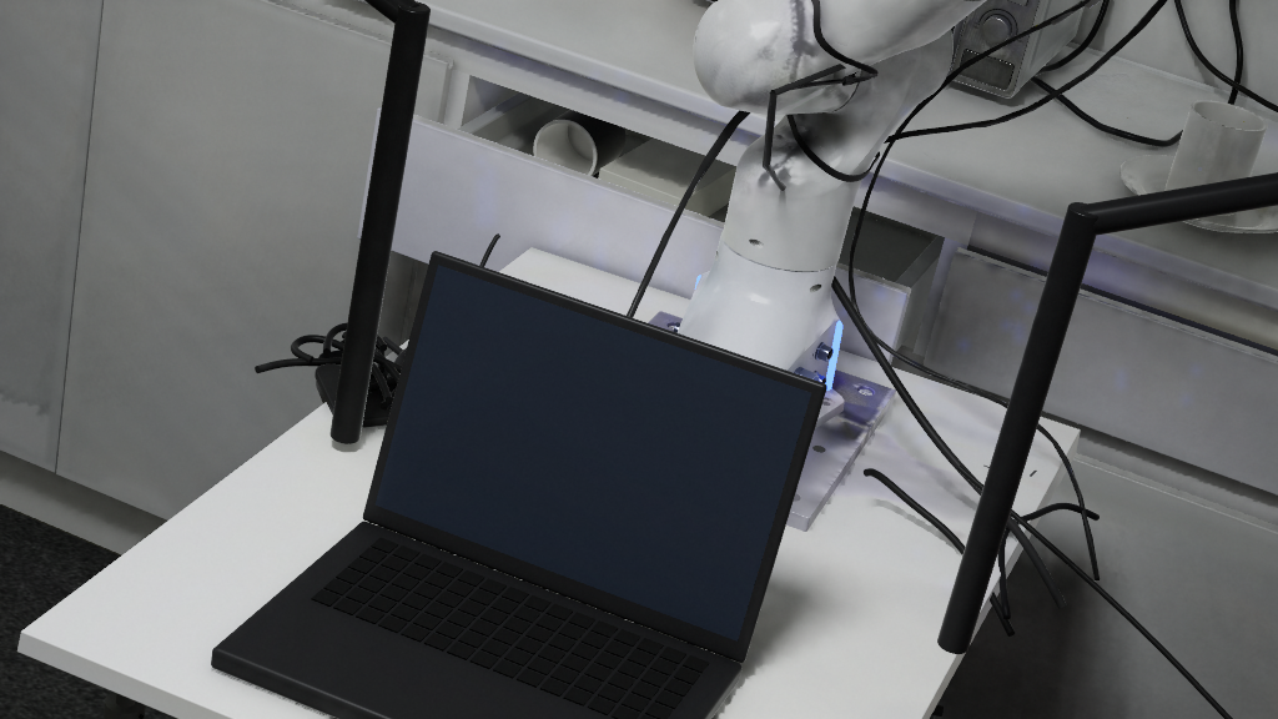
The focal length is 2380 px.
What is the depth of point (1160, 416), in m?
2.474
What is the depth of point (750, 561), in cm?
179.6
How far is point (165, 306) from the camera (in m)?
2.925
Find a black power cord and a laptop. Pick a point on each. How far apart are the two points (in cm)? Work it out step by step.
Black power cord: at (1191, 40), depth ≈ 286.1 cm
Laptop: at (547, 464), depth ≈ 184.0 cm
Difference across the image ≈ 86.8 cm
Depth difference = 286.1 − 184.0 = 102.1 cm
Straight-line distance = √(difference across the image² + depth difference²) = √(86.8² + 102.1²) = 134.0 cm
